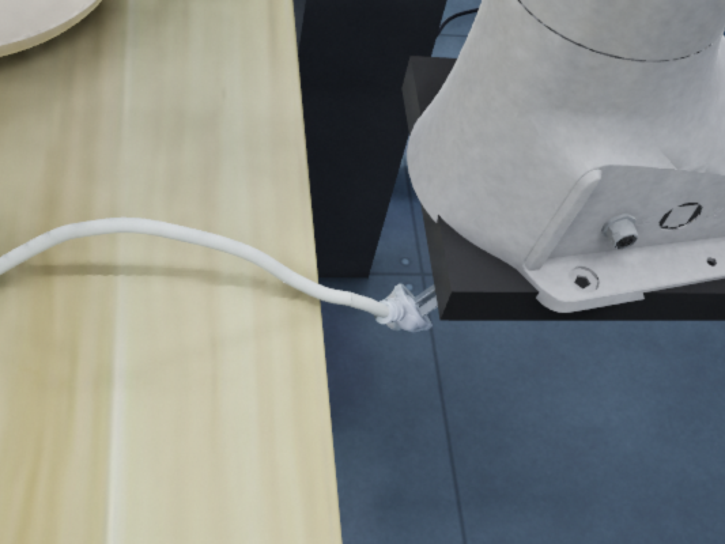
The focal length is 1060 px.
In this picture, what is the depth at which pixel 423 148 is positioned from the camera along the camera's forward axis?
1.894 feet

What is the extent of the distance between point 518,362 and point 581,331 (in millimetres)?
110

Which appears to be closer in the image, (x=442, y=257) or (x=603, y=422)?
(x=442, y=257)

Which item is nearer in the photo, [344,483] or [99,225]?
[99,225]

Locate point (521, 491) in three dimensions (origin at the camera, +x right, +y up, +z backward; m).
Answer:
(0.195, -0.269, -1.300)

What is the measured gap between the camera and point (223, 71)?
2.101 feet

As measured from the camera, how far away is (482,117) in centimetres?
52.3

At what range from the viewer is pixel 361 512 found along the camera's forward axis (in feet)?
4.11

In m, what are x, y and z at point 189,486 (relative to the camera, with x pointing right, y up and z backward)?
(-0.079, -0.098, -0.486)

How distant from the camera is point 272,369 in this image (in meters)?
0.53

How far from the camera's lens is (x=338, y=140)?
1.21 metres

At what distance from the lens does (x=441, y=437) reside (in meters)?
1.32

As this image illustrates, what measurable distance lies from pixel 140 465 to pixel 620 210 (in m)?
0.26

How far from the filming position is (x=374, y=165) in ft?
4.11

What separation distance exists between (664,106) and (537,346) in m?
0.96

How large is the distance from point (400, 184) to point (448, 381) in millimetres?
330

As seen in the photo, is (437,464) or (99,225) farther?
(437,464)

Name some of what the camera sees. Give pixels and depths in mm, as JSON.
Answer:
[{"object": "white power cord", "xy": [367, 305], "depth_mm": 558}]
